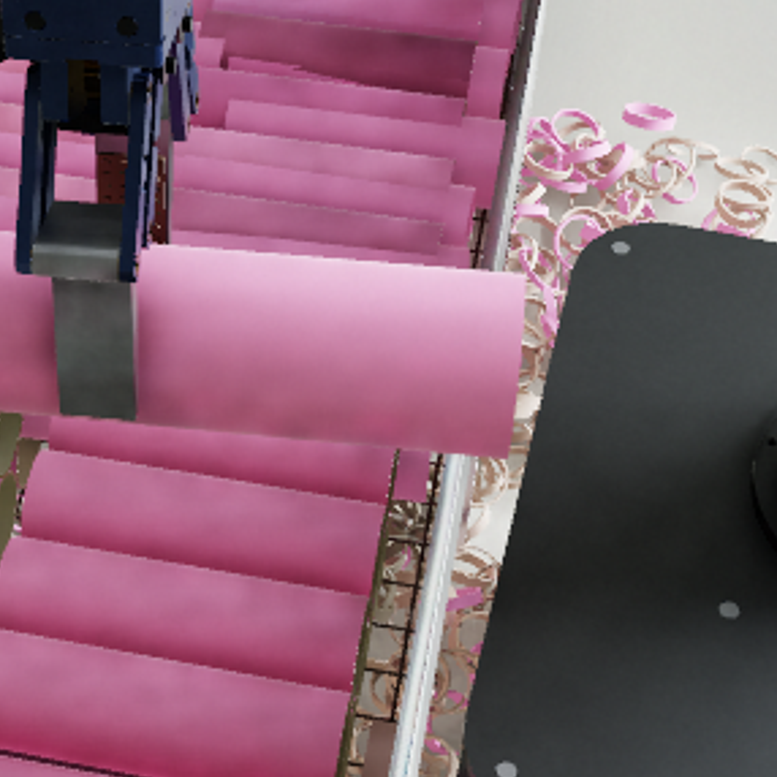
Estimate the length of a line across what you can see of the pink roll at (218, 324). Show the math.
True size ≈ 5.2 cm
Endpoints: (210, 431), (225, 250)
Size in the image = √((225 − 210)² + (431 − 250)²) = 182 px
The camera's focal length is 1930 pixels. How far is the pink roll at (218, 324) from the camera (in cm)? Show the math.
Distance = focal length × true size ÷ size in the image = 1930 × 5.2 ÷ 182 = 55.1 cm
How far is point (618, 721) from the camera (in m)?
1.176
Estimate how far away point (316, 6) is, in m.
1.216
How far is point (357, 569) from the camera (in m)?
0.891
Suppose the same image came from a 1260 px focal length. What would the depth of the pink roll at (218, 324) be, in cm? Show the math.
Distance = focal length × true size ÷ size in the image = 1260 × 5.2 ÷ 182 = 36.0 cm
